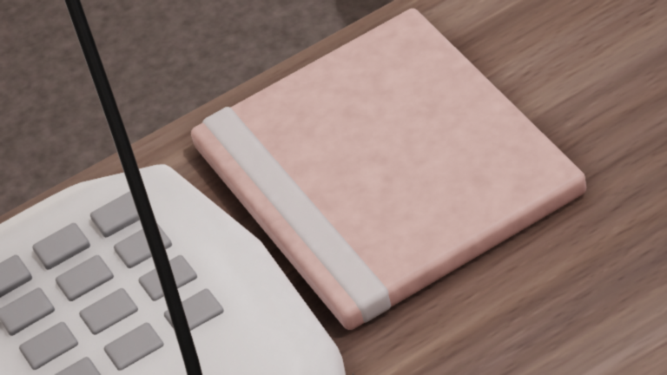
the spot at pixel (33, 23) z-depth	177.9 cm
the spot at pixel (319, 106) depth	59.0 cm
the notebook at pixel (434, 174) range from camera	56.5 cm
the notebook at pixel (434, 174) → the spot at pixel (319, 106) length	4.3 cm
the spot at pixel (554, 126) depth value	58.1 cm
